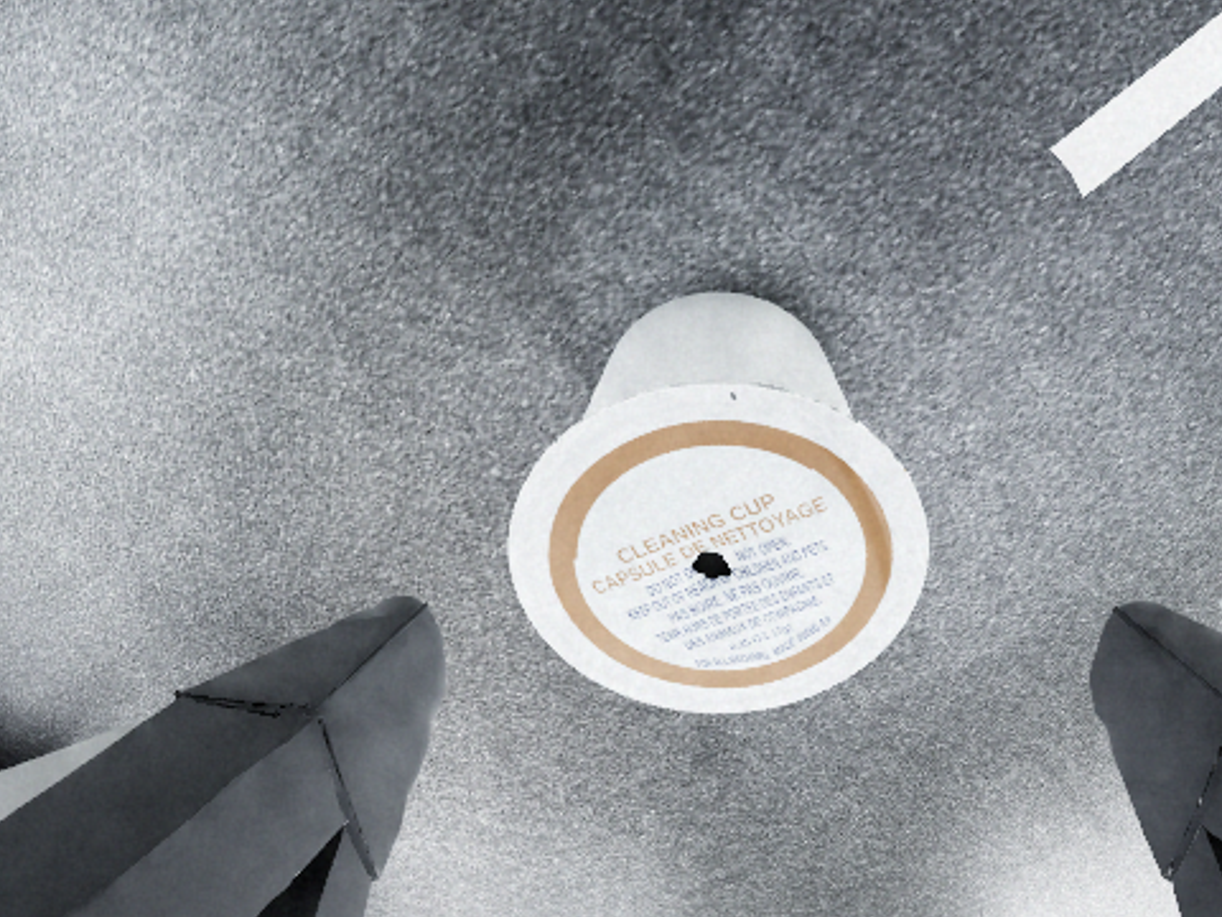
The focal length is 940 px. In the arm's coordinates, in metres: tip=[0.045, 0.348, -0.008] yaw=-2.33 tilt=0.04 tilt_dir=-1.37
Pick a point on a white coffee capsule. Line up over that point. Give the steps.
White coffee capsule: at (706, 431)
Going straight down, the gripper lands at: (766, 537)
Gap right in the picture: about -0.007 m
Gap up in the picture: about 0.016 m
Picture right, in the arm's axes = (cos(yaw), sin(yaw)) = (cos(-2.33), sin(-2.33)) = (-0.688, -0.725)
Picture up, in the arm's axes = (-sin(yaw), cos(yaw)) = (0.725, -0.688)
Move = gap right * picture right + gap up * picture up = -0.007 * (-0.688, -0.725) + 0.016 * (0.725, -0.688) = (0.016, -0.006) m
Goal = tip + move = (0.045, 0.348) + (0.016, -0.006) = (0.061, 0.342) m
Distance to move = sqrt(0.016^2 + (-0.006)^2) = 0.017 m
Lined up already (within 0.02 m)? 0.017 < 0.02, so yes
